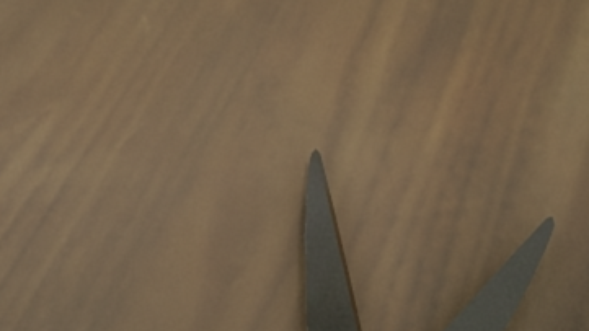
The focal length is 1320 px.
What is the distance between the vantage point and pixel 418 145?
1.200 feet

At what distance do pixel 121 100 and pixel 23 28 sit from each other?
3.9cm

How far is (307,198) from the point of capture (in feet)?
1.12

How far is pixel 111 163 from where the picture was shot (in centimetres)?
35.0

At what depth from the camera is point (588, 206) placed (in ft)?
1.18

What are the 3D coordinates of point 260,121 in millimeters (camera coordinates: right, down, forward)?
(-10, -12, 365)

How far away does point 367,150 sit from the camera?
363mm

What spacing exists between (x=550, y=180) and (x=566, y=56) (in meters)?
0.05

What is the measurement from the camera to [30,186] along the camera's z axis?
0.34 metres

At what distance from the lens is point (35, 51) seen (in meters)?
0.37

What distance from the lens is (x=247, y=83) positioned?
37.3 centimetres

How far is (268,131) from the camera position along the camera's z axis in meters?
0.36

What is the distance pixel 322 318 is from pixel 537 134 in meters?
0.09

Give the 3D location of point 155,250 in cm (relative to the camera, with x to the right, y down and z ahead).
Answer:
(-3.5, 2.2, 33.5)

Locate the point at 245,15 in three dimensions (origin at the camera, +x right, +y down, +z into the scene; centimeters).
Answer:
(-1.5, -4.5, 39.0)
